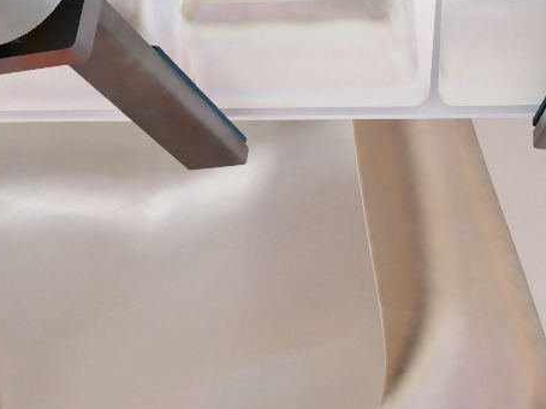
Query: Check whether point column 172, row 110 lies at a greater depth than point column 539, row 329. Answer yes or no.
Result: no
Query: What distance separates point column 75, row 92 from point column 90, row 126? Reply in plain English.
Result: Measured in 3D, the distance from point column 75, row 92 to point column 90, row 126 is 333 millimetres.
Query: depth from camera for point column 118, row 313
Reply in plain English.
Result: Seen from the camera, point column 118, row 313 lies at a depth of 699 millimetres.
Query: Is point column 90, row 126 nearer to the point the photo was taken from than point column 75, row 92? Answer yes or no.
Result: no
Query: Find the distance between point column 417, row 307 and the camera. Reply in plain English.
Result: Point column 417, row 307 lies at roughly 424 millimetres from the camera.
